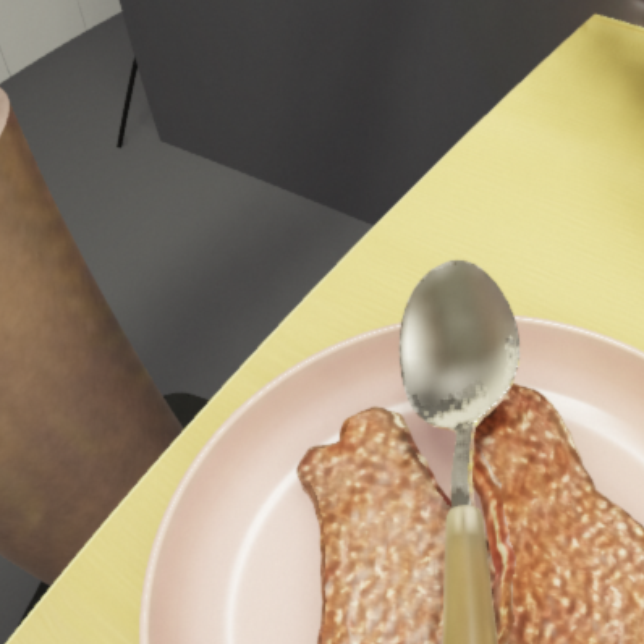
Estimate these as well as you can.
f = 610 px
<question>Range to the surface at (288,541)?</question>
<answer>About 8.1 inches.</answer>
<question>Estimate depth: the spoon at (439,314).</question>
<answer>About 7.5 inches.</answer>
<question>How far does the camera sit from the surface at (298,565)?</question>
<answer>About 7.8 inches.</answer>
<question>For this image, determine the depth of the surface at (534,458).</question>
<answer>About 7.4 inches.</answer>
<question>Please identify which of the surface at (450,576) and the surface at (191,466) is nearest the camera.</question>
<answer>The surface at (450,576).</answer>
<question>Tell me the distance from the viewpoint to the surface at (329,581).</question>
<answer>About 7.1 inches.</answer>
